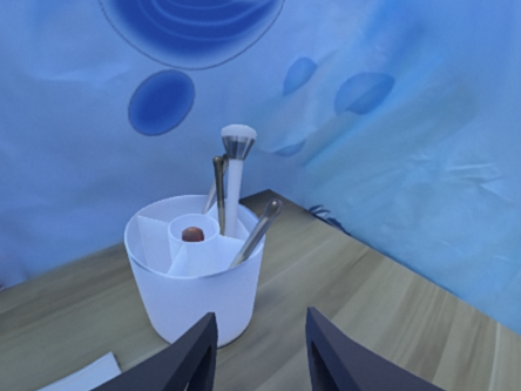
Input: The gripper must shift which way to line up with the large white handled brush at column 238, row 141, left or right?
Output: It's left for the large white handled brush at column 238, row 141.
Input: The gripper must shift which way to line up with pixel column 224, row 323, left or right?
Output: It's left for pixel column 224, row 323.
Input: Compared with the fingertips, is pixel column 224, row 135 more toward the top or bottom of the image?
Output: Pixel column 224, row 135 is nearer the top of the image than the fingertips.
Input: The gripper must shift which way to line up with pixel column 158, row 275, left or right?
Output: It's left for pixel column 158, row 275.
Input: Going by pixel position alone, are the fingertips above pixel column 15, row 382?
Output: Yes.
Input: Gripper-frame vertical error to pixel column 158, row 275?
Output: The up/down offset of pixel column 158, row 275 from the tool axis, in the gripper frame, is 1.5 cm down.
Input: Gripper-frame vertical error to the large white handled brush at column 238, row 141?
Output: The up/down offset of the large white handled brush at column 238, row 141 from the tool axis, in the gripper's own frame, is 6.2 cm up.
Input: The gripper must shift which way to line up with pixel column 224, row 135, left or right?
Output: It's left for pixel column 224, row 135.
